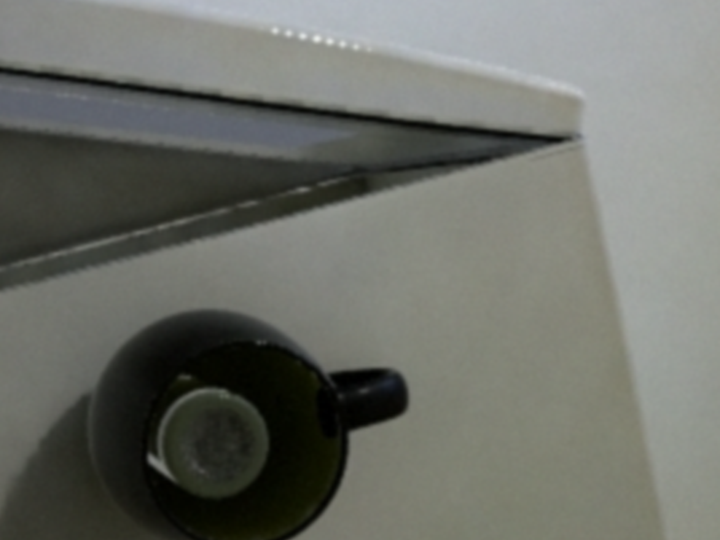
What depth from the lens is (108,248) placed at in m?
0.955

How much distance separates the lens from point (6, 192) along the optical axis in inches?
38.71

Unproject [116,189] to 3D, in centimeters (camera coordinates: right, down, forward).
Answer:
(-16.1, -5.4, 100.8)

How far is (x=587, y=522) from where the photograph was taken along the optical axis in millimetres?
783

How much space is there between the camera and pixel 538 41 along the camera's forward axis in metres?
1.106

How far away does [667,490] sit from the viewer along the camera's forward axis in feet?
3.774

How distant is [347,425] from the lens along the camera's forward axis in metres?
0.643

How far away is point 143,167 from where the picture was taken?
101.3cm

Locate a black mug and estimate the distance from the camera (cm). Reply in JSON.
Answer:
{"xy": [280, 382], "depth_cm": 70.4}

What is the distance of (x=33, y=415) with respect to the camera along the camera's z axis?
0.691 metres

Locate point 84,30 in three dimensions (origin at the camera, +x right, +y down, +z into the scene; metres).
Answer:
(-0.125, -0.109, 0.694)
